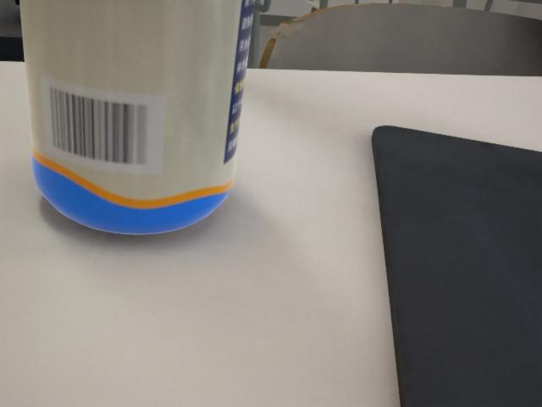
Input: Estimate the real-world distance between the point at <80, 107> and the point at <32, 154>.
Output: About 1.4 inches
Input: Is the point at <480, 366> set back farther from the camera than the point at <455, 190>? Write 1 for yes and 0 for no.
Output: 0
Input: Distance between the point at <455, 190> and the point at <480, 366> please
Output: About 4.3 inches
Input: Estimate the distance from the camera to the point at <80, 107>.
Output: About 5.6 inches
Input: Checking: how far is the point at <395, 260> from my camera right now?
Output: About 6.7 inches
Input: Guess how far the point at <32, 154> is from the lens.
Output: About 6.5 inches
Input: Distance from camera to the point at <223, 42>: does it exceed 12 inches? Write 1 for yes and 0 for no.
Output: 0
